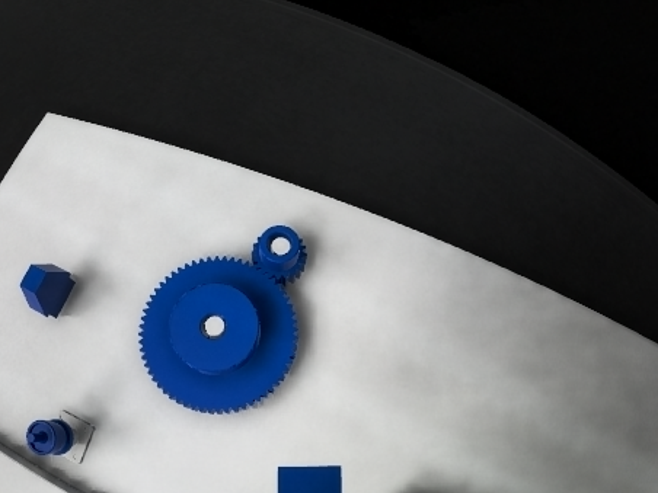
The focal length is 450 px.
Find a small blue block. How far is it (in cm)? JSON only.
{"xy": [50, 282], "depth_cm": 16.6}
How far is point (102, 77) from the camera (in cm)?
22.9
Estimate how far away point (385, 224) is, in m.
0.196
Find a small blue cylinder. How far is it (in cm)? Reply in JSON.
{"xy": [54, 432], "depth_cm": 14.5}
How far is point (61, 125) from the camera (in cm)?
21.2
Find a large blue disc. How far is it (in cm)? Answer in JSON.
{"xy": [198, 294], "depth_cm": 16.5}
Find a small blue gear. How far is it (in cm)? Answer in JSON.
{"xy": [280, 263], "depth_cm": 17.0}
